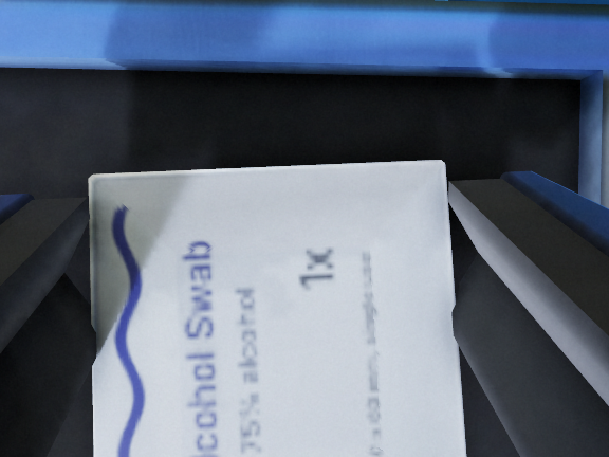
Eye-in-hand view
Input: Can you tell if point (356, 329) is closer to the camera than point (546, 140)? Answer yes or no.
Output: yes
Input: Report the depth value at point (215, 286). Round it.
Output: 4 inches
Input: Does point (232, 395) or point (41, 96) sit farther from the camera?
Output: point (41, 96)
